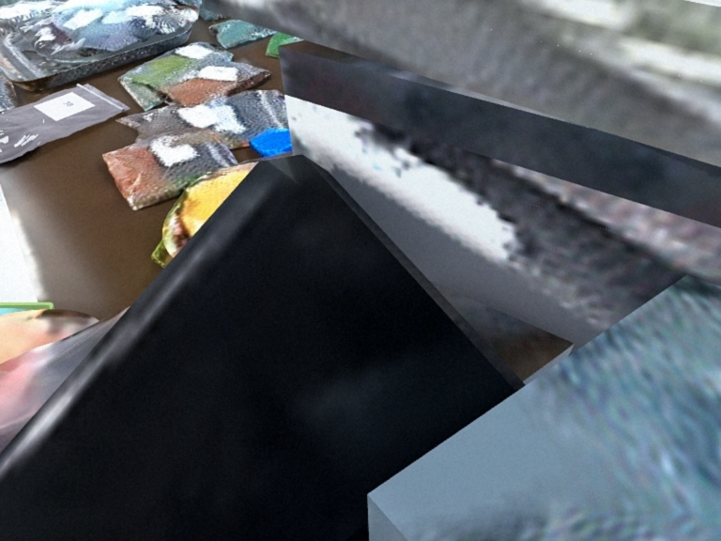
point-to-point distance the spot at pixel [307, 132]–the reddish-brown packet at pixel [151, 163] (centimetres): 18
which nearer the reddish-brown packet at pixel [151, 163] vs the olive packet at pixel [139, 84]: reddish-brown packet
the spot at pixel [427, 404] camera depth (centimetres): 9
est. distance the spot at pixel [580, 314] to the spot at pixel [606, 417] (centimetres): 5
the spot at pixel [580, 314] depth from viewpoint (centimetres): 12
